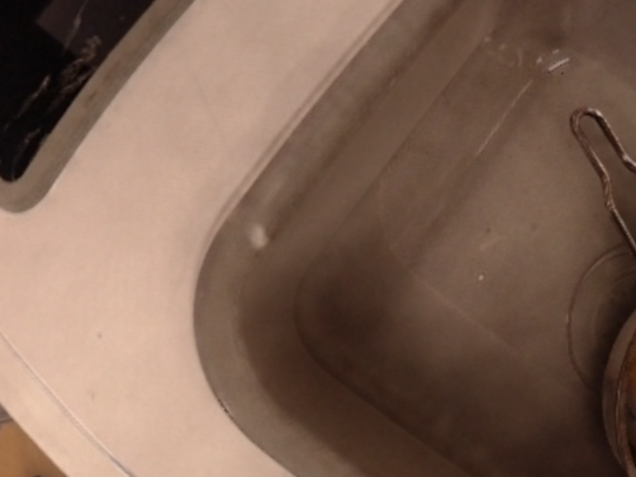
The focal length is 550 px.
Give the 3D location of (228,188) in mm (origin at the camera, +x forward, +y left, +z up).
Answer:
(136, 22, 12)

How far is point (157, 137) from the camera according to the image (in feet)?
0.464

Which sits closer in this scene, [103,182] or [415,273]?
[103,182]

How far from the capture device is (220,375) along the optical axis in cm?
12.5

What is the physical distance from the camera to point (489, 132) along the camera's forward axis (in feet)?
0.632

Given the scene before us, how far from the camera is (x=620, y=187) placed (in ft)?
0.599

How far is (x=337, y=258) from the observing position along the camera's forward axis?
194mm

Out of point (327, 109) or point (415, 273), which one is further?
point (415, 273)

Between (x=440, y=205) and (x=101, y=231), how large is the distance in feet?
0.376

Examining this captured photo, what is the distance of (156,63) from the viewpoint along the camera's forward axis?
14.5 centimetres

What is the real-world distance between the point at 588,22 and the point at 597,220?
0.242 ft

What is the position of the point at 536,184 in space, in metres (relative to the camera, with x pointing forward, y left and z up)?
(0.188, -0.079, 0.020)

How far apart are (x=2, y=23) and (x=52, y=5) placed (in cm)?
2.1

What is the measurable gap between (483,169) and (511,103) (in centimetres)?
2.9

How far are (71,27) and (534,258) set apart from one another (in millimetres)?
172

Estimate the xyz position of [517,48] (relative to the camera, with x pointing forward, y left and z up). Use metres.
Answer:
(0.195, -0.076, 0.075)

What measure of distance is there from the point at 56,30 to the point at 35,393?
10.6 centimetres

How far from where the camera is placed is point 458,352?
0.184 m

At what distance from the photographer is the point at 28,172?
14.2 cm

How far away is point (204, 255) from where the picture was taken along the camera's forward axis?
135 millimetres
